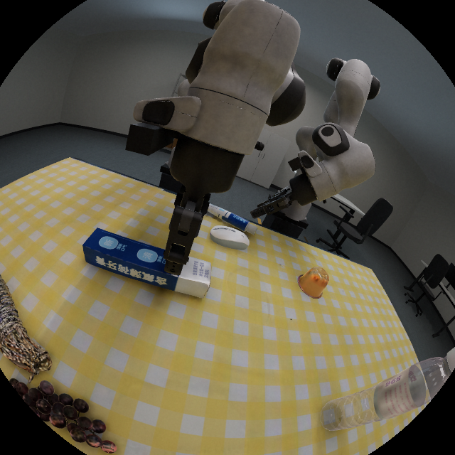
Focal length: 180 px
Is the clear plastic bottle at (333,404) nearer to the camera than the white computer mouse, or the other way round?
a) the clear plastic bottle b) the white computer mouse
a
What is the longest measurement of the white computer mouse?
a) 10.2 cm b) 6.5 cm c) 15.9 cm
a
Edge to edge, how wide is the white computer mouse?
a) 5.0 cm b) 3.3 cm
a
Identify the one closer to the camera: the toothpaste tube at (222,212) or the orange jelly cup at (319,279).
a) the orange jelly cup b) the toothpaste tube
a
